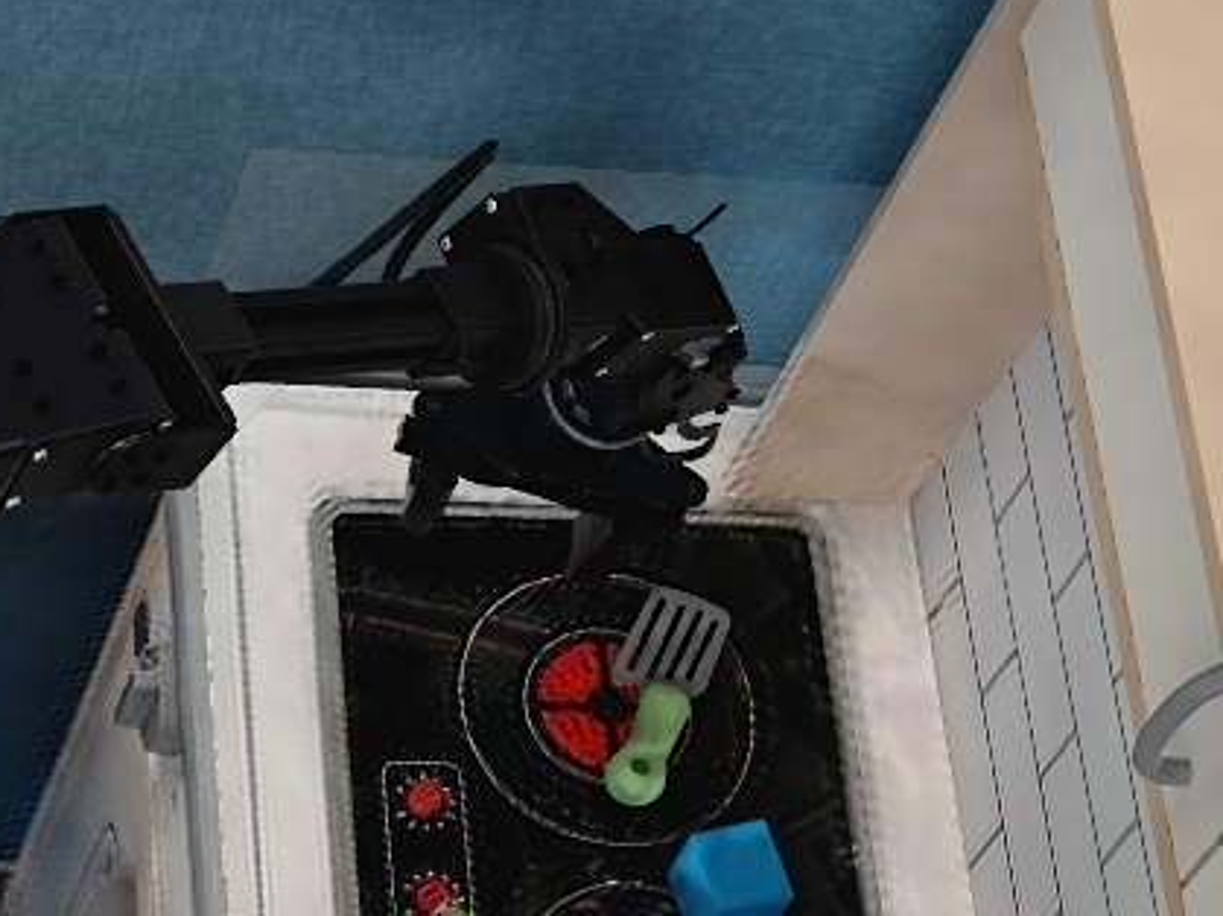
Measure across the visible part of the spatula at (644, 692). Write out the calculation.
Physical size ≈ 3.0 cm
Opposite edges: (610, 678), (688, 711)
Size in pixels = √((688 − 610)² + (711 − 678)²) = 85 px
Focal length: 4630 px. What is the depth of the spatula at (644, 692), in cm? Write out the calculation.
Depth = focal length × physical size ÷ size in pixels = 4630 × 3.0 ÷ 85 = 163.4 cm
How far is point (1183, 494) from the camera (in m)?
1.306
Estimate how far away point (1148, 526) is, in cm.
132.9
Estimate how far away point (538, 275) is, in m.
1.365
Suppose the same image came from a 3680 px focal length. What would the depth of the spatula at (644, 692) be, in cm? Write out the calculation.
Depth = focal length × physical size ÷ size in pixels = 3680 × 3.0 ÷ 85 = 129.9 cm
